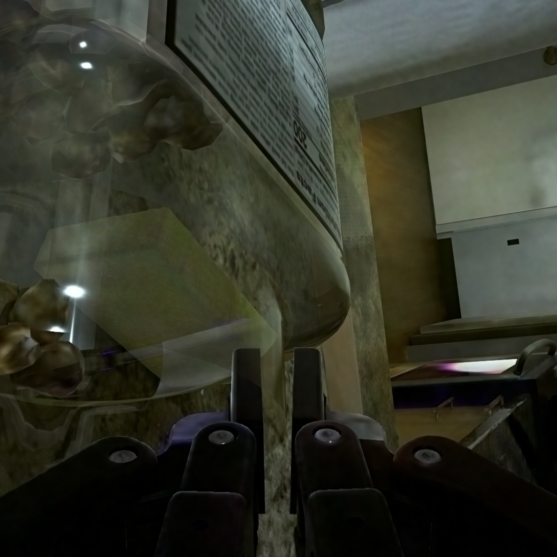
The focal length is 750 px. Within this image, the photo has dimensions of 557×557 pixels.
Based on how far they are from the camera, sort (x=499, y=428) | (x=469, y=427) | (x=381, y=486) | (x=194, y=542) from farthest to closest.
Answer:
(x=469, y=427) > (x=499, y=428) > (x=381, y=486) > (x=194, y=542)

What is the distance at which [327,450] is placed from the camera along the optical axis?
0.442 feet

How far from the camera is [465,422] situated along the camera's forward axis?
6.063 ft

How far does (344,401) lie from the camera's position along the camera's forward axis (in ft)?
2.807

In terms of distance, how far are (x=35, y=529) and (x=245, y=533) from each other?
33 mm

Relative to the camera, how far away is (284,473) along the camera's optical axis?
0.511 m

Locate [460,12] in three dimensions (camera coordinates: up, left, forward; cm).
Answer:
(14.9, -10.2, 41.9)

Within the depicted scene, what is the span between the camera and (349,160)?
101.9 cm

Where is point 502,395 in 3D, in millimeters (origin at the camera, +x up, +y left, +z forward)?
(-314, -599, 2025)

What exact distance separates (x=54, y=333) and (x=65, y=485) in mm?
125

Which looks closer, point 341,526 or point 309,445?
point 341,526

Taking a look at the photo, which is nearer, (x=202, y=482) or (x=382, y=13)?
(x=202, y=482)

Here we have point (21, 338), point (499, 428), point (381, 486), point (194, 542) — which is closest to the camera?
point (194, 542)

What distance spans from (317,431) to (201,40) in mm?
83

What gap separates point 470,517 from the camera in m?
0.125

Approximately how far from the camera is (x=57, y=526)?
11.9cm

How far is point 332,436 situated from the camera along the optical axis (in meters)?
0.139

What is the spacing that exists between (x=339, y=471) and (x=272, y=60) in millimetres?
111

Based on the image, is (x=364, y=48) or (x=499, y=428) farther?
(x=499, y=428)

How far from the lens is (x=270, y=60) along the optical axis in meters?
0.191

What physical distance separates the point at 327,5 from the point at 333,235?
278 mm

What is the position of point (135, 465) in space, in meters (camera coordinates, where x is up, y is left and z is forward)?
(-0.033, 0.025, 0.131)
